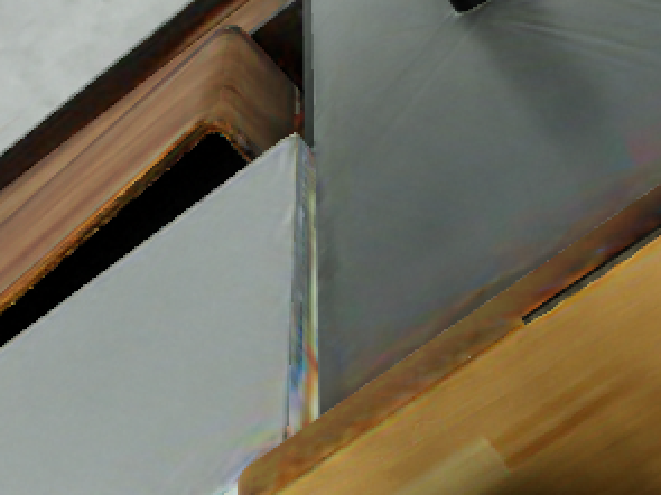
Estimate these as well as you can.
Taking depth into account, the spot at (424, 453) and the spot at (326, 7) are 0.264 m apart.
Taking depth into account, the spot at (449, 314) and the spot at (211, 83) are 0.256 m apart.
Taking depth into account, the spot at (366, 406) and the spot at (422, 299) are 0.031 m apart.
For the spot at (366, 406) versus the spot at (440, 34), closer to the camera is the spot at (366, 406).
